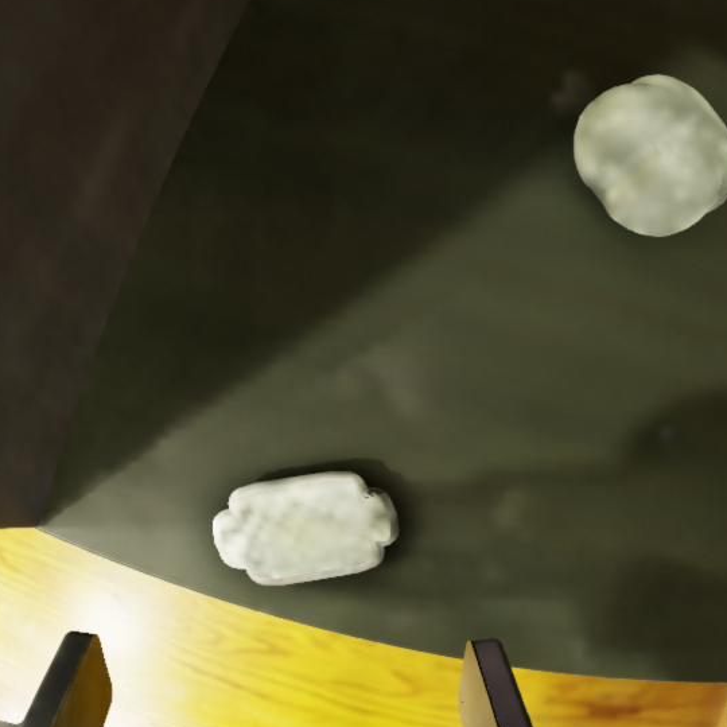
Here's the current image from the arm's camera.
<question>How far must the end effector move forward until its tips are level with the small stone located at 641,160?
Options: 3.3 in | 1.0 in | 6.1 in | 1.8 in</question>
<answer>3.3 in</answer>
<question>How far must the end effector move forward until its tips are level with the long pebble located at 272,543?
Options: 1.6 in | 0.6 in | 0.9 in | 2.7 in</question>
<answer>1.6 in</answer>
<question>How far must the end effector move forward until its tips are level with point 611,263?
Options: 3.9 in | 1.2 in | 2.1 in</question>
<answer>3.9 in</answer>
<question>How far must the end effector move forward until its tips are level with point 502,181?
Options: 2.6 in | 4.6 in</question>
<answer>4.6 in</answer>
<question>Going by the picture from the wrist, should the gripper shift up or shift down to point at the small stone located at 641,160?
Options: down | up</question>
<answer>up</answer>
<question>Gripper needs to go left or right to reach the small stone located at 641,160?
Options: right | left</question>
<answer>right</answer>
<question>In the wrist camera image, what side-to-side and up-down translation aligns the tool tip with the long pebble located at 272,543 in inches?</question>
<answer>left 0.2 in; up 0.1 in</answer>
<question>How much left-right adjustment before the fingers are lined up with point 502,181?
Options: left 3.0 in | right 3.0 in</question>
<answer>right 3.0 in</answer>
